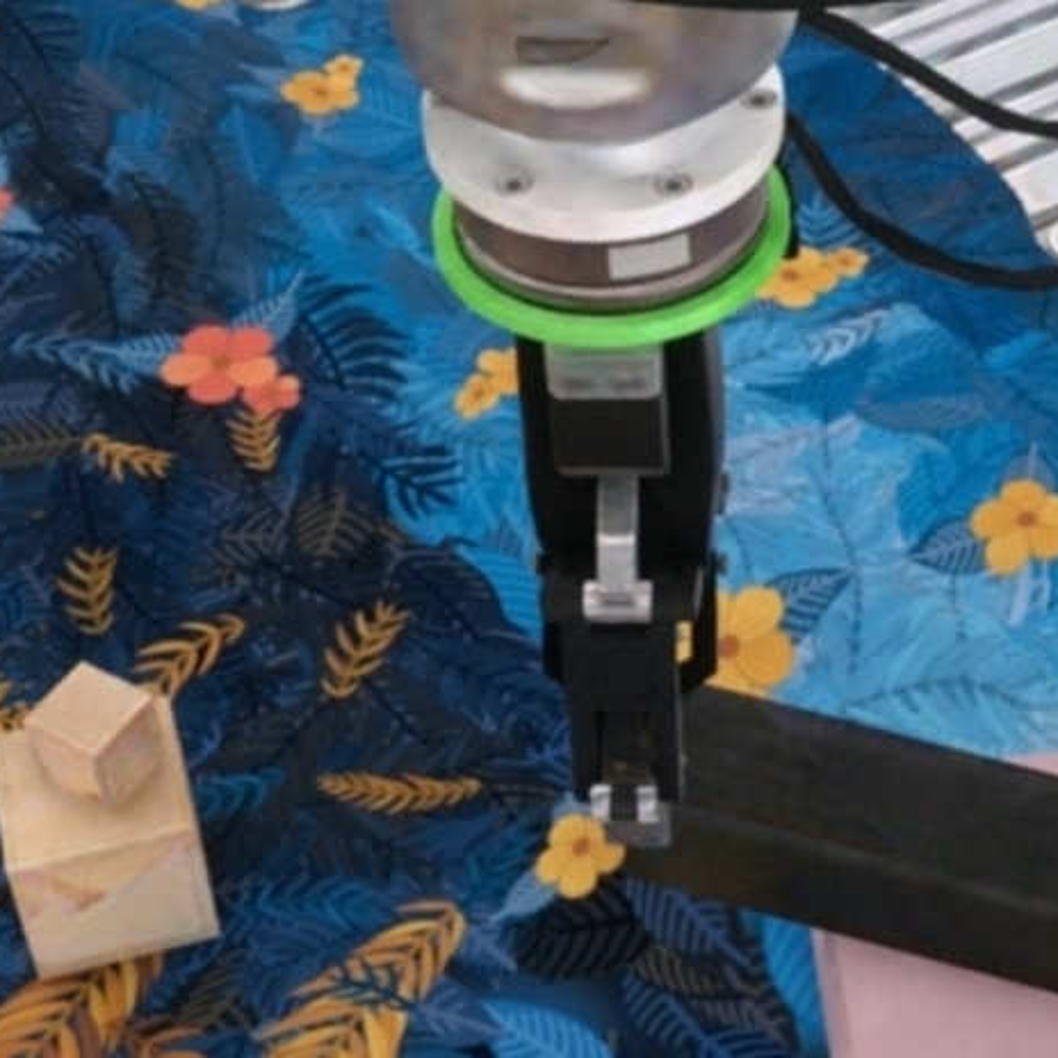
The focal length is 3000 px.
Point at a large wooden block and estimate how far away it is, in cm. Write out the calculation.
Position in the image: (142, 856)
Endpoints: (4, 860), (195, 816)
Size in the image = √((195 − 4)² + (860 − 816)²) = 196 px
Real size ≈ 6.1 cm
Distance = focal length × real size / size in the image = 3000 × 6.1 / 196 = 93.4 cm
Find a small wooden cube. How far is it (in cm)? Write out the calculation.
Position in the image: (103, 758)
Endpoints: (50, 784), (143, 691)
Size in the image = √((143 − 50)² + (784 − 691)²) = 132 px
Real size ≈ 4.5 cm
Distance = focal length × real size / size in the image = 3000 × 4.5 / 132 = 102.3 cm
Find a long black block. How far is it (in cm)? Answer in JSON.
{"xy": [796, 774], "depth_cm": 90.8}
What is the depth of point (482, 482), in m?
1.155
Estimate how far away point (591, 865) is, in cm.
101.0
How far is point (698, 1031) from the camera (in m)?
0.978
